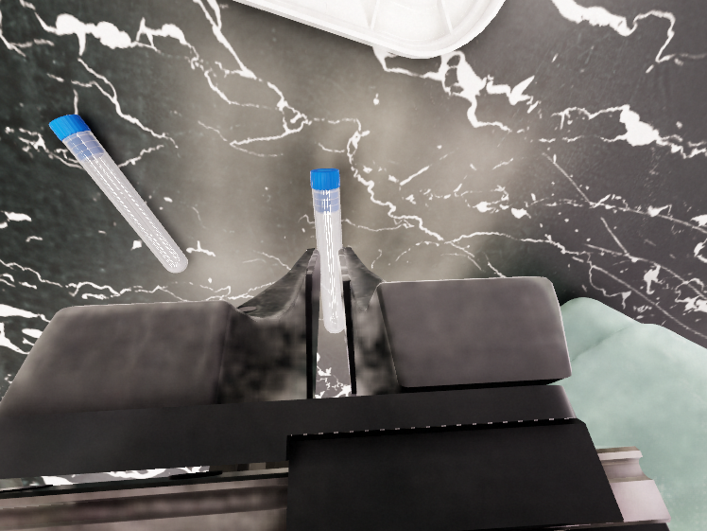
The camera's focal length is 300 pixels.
[request] Tell me the distance from the camera to the blue capped test tube at pixel (150, 236).
[reply] 6.1 inches
[request] How far does the blue capped test tube at pixel (150, 236) sit from point (562, 235)?
[reply] 9.2 inches
[request] Okay, how far behind point (56, 17) does point (528, 262) sit?
[reply] 2.6 inches
[request] In terms of depth, which comes first from the camera: point (132, 258) or point (90, 22)?
[reply] Point (90, 22)
